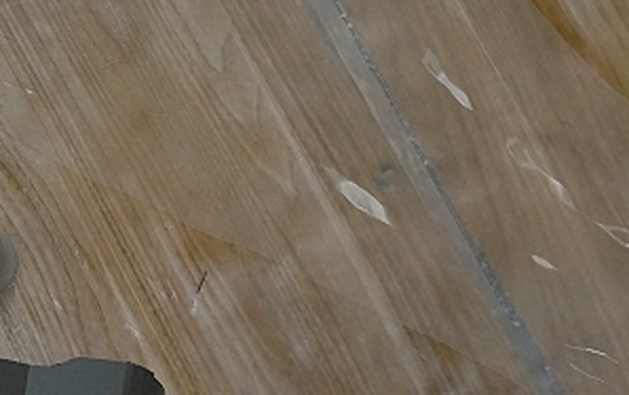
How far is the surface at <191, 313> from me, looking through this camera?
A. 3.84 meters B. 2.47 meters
A
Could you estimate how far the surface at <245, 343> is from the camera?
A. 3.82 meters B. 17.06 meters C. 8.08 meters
A
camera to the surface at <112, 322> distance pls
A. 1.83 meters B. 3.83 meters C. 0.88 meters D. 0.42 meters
B
